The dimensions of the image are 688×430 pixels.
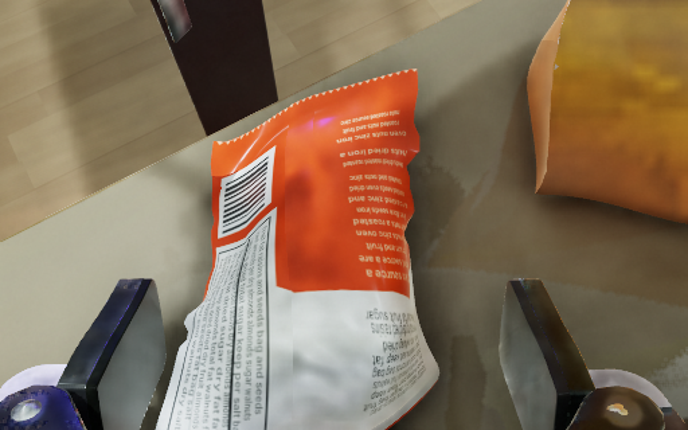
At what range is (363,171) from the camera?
15.5cm

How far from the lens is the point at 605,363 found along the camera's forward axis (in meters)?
0.166

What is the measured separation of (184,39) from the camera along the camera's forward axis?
0.593 m

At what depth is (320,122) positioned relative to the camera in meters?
0.167

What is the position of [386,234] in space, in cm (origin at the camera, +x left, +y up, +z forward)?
(-1.0, -0.4, 14.7)

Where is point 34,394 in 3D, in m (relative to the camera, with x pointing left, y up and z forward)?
(0.048, -0.028, 0.099)

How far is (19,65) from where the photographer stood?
1260mm

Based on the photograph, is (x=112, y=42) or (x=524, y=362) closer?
(x=524, y=362)

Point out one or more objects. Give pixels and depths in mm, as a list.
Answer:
- orange white sachet (255, 355): 136 mm

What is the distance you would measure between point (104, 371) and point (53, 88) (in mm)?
1280

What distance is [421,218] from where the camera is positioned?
0.180 m

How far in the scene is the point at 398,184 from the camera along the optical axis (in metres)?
0.159

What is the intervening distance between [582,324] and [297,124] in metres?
0.093

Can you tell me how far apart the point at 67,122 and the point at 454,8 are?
799 millimetres

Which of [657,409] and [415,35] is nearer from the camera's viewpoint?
[657,409]

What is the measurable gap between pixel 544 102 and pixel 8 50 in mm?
1347

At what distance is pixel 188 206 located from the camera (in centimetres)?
18.1

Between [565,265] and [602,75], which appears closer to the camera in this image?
[602,75]
